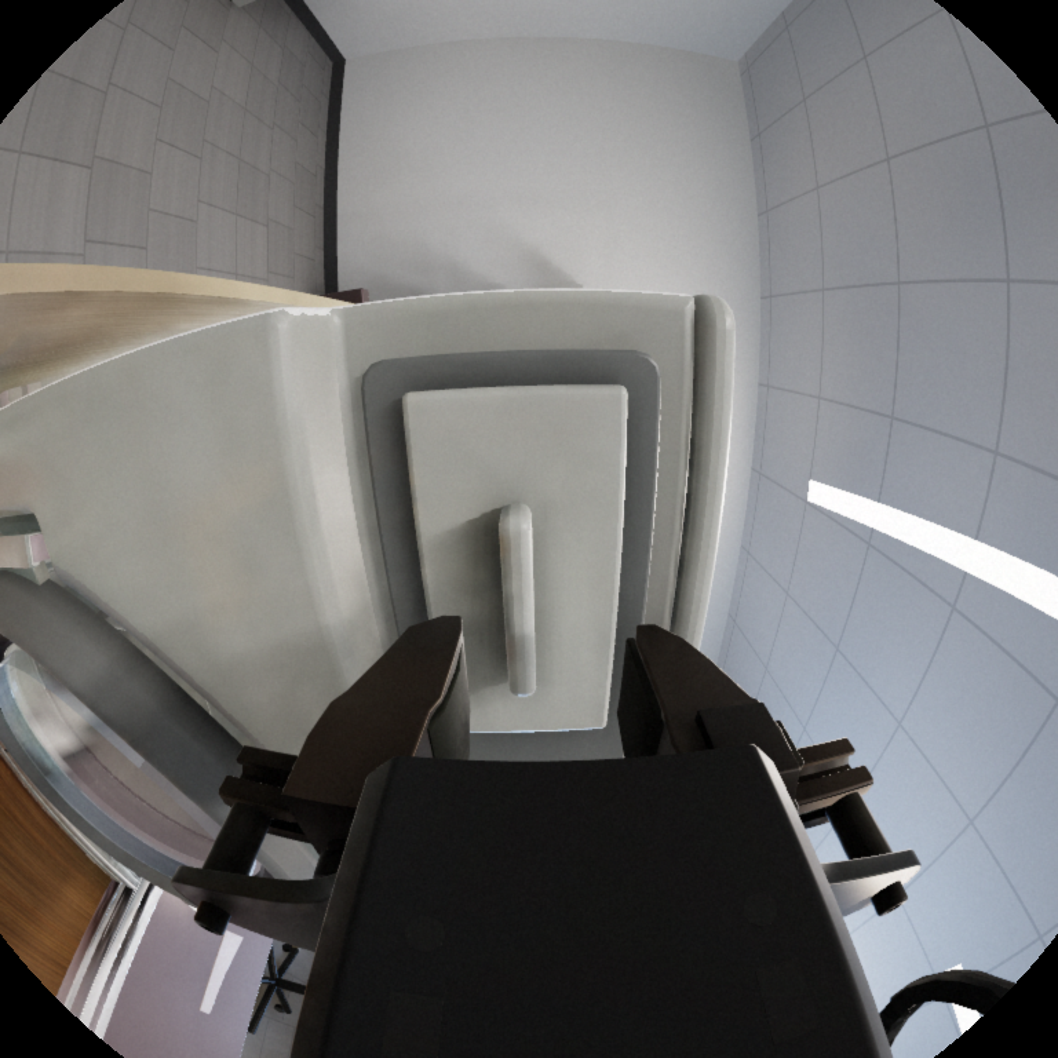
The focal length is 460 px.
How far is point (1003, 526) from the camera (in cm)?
96.6
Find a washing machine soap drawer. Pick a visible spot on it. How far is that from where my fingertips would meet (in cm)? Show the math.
Where the fingertips would meet: pixel (542, 645), depth ~ 9.7 cm
Washing machine soap drawer: pixel (533, 536), depth ~ 10.6 cm
Forward = object depth - fingertip depth = 10.6 - 9.7 = 0.9 cm
Right of the fingertips ~ -0.2 cm
Down from the fingertips ~ -2.3 cm
Distance = sqrt(forward**2 + right**2 + down**2) = sqrt(0.9**2 + (-0.2)**2 + (-2.3)**2) = 2.5 cm
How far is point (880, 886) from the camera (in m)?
0.034
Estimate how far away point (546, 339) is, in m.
0.096
